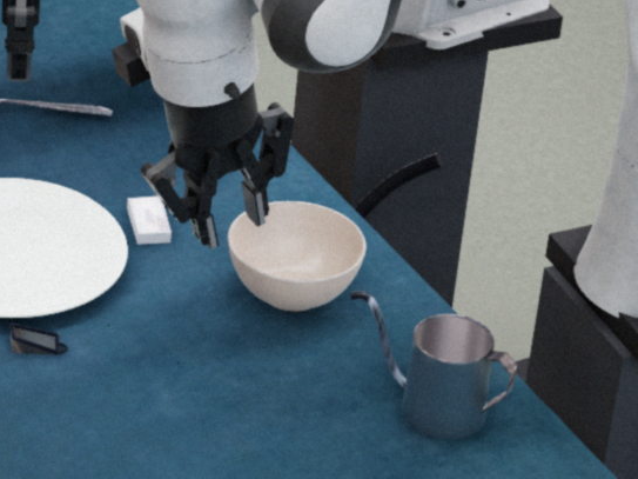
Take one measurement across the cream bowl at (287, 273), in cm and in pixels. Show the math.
True size ≈ 11.8 cm
Edges: (230, 255), (364, 255)
Size in the image = 364 - 230 = 134 px
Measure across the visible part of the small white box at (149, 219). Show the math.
True size ≈ 3.3 cm
Edges: (131, 224), (166, 215)
Size in the image = √((166 - 131)² + (224 - 215)²) = 36 px
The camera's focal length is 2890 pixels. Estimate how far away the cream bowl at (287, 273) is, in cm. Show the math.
Distance from the camera = focal length × true size / size in the image = 2890 × 11.8 / 134 = 254.5 cm
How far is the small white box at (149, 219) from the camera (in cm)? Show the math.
Distance from the camera = focal length × true size / size in the image = 2890 × 3.3 / 36 = 264.9 cm
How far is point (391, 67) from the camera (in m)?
2.86
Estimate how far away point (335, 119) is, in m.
2.95
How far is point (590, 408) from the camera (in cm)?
256.5
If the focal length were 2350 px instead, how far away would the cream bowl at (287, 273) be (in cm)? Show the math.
Distance from the camera = focal length × true size / size in the image = 2350 × 11.8 / 134 = 206.9 cm
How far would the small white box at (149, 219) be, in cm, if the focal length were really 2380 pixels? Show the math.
Distance from the camera = focal length × true size / size in the image = 2380 × 3.3 / 36 = 218.2 cm
